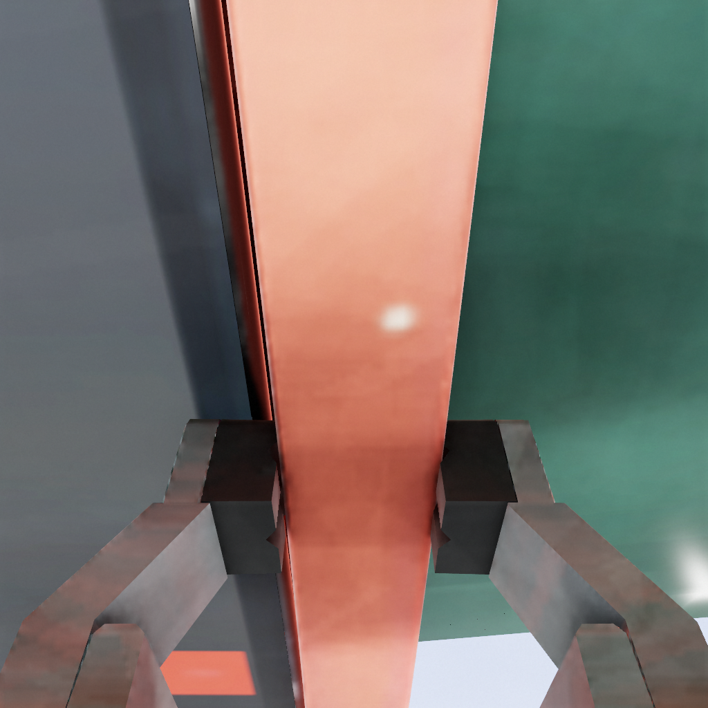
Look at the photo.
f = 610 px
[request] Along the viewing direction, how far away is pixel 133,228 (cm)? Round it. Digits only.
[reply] 8
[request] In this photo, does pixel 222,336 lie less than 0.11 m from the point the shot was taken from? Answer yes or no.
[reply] yes
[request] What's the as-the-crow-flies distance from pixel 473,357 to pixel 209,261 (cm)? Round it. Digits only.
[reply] 7
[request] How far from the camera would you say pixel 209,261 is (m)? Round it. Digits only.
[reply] 0.08
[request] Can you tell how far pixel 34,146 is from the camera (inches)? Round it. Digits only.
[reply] 3
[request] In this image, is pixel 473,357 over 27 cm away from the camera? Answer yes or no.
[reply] no
